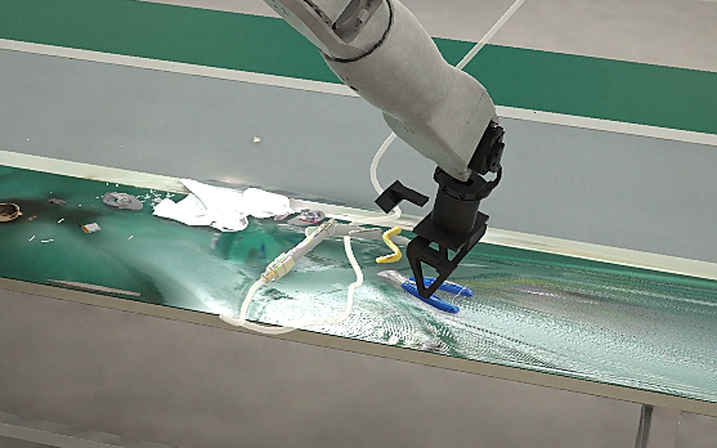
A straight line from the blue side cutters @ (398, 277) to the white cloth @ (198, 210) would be 0.34 meters long.
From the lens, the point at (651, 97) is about 2.39 meters away.
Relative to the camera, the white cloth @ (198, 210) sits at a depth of 1.93 meters.
